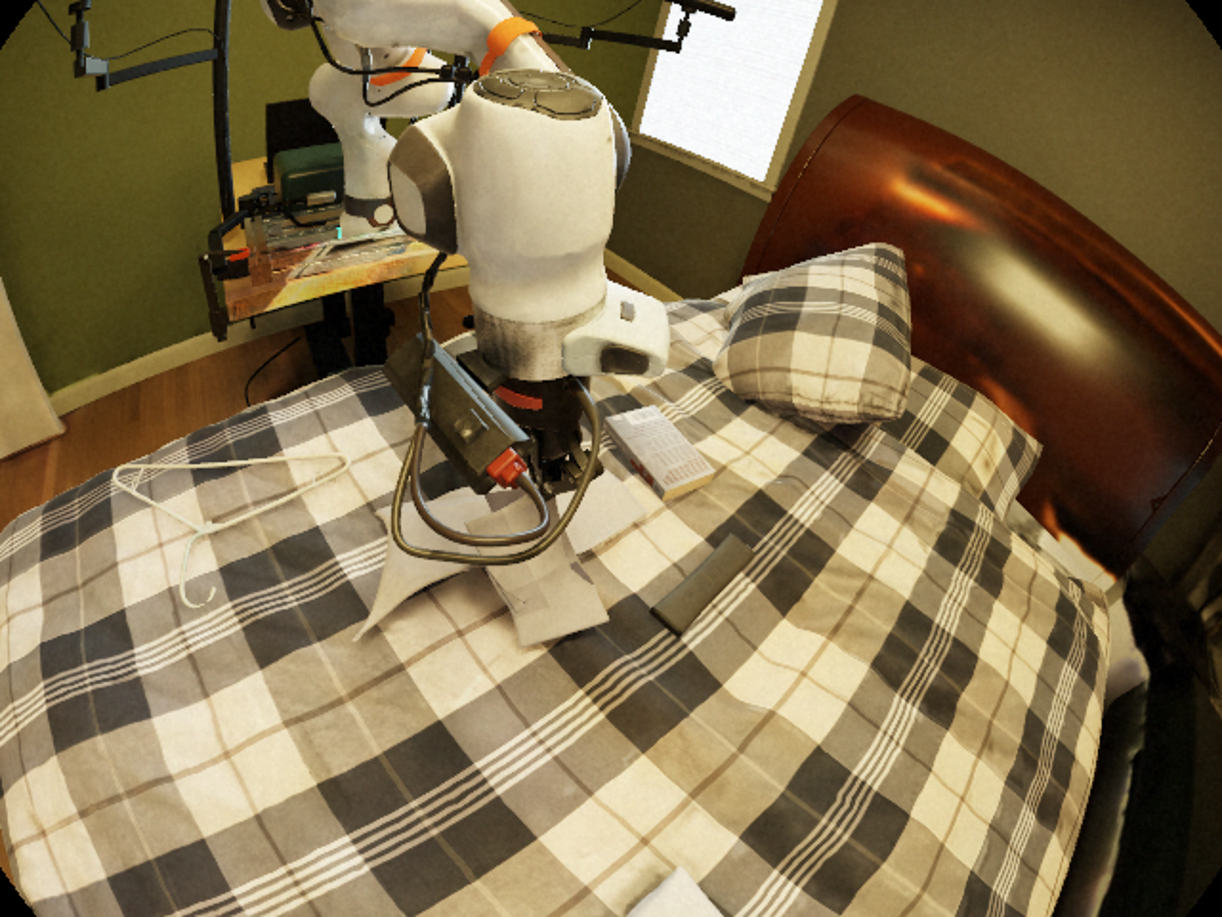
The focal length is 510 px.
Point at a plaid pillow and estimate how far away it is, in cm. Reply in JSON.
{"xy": [835, 365], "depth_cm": 84.5}
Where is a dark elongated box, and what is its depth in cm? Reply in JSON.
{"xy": [692, 598], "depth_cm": 62.1}
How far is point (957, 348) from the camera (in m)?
1.217
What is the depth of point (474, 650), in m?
0.538
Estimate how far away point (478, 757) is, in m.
0.452
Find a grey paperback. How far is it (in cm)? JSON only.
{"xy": [638, 436], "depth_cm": 81.3}
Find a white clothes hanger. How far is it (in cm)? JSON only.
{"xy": [205, 530], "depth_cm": 51.5}
